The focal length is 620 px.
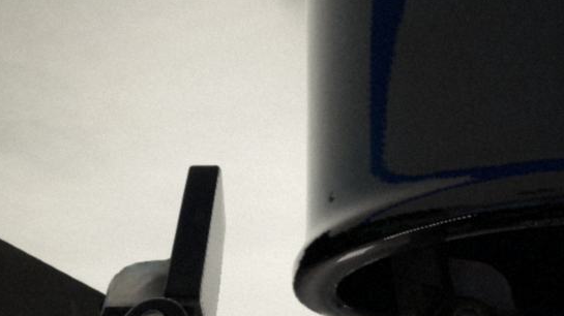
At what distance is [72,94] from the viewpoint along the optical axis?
0.238 m

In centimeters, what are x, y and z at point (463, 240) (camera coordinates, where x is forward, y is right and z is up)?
(18.2, 5.3, -2.4)

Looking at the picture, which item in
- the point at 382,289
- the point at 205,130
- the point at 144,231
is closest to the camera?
the point at 382,289

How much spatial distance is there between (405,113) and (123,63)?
13.5 centimetres

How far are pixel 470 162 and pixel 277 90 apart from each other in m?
0.141

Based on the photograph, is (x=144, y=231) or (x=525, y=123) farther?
(x=144, y=231)

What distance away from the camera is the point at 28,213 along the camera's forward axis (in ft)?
1.156

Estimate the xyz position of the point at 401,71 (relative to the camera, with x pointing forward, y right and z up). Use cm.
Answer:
(11.6, 2.2, 1.6)

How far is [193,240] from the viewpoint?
5.01 inches

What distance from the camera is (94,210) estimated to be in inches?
13.69

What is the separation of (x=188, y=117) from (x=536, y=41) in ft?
0.553

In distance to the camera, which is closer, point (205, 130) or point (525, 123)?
point (525, 123)

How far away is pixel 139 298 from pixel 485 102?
0.073 metres

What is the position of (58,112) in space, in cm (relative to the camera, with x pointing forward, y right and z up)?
(25.0, -8.9, 1.8)

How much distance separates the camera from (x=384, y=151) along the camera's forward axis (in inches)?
4.41

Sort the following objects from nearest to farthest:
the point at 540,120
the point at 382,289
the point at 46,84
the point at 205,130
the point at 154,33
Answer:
the point at 540,120, the point at 382,289, the point at 154,33, the point at 46,84, the point at 205,130

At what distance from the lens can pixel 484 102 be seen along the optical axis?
0.340 ft

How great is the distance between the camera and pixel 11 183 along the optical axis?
314 mm

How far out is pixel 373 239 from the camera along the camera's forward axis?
0.104 meters

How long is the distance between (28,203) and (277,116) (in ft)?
0.546

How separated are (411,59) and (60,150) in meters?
0.207

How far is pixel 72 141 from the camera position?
273mm
